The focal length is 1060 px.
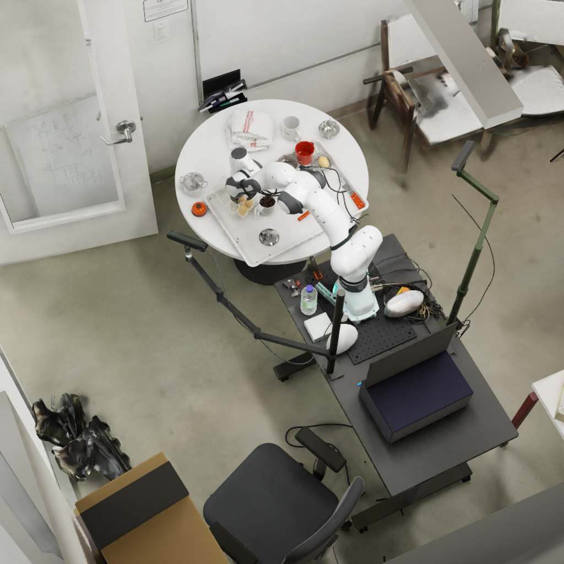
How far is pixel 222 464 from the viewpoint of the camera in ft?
16.66

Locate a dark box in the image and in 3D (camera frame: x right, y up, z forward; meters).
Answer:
(401, 378), at (0.480, -0.389, 4.266)

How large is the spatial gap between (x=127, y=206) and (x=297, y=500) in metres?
1.77

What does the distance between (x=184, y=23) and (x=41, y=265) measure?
1540 millimetres

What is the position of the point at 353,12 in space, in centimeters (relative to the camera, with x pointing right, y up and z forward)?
(35.9, 134.5, 530.1)

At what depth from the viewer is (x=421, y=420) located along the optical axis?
165.52 inches

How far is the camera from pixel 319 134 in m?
5.11

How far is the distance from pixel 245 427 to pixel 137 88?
1.72m

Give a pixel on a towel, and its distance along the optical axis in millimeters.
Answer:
[244,121], 5042 millimeters

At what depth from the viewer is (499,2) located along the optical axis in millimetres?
5495

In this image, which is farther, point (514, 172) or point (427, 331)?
point (514, 172)

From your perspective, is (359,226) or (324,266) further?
(359,226)

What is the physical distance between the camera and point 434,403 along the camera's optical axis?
4220 millimetres

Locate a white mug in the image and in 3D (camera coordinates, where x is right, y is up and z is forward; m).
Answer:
[288, 130], at (0.033, 0.717, 5.012)

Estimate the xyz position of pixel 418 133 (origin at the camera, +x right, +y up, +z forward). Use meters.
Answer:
(0.715, 0.778, 5.542)

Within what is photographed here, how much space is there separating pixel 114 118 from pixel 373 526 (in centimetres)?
221.7

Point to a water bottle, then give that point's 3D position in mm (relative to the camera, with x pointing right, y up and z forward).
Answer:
[308, 295], at (111, -56, 4401)

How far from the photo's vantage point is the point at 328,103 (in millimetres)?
5893

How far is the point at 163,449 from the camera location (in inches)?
201.04

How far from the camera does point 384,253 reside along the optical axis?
15.412 ft

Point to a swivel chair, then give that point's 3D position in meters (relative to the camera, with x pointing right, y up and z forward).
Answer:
[270, 495], at (-0.048, -0.916, 4.542)
